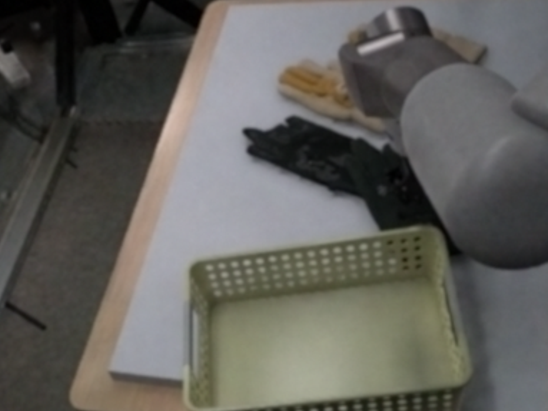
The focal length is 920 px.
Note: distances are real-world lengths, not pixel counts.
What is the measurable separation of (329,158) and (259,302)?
0.788 feet

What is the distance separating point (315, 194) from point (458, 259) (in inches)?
8.23

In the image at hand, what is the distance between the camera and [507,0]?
142.4cm

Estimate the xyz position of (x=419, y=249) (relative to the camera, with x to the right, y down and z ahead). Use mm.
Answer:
(171, 53, 1115)

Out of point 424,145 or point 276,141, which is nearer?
point 424,145

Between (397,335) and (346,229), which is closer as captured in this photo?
(397,335)

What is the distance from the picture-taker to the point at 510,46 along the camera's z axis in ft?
4.44

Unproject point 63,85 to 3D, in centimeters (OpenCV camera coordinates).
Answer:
(-54.0, -31.0, 235.6)

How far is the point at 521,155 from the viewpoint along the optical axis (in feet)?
1.77

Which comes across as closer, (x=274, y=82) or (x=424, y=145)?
(x=424, y=145)

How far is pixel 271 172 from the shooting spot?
49.49 inches

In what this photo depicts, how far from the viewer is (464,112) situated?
60.2 cm

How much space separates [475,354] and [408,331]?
76 mm

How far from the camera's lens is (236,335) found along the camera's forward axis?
1.08 m

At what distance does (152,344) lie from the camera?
1.09 meters

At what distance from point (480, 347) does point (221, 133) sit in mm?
494

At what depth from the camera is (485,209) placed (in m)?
0.55

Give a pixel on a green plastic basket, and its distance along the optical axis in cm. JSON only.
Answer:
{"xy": [384, 378], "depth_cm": 101.2}
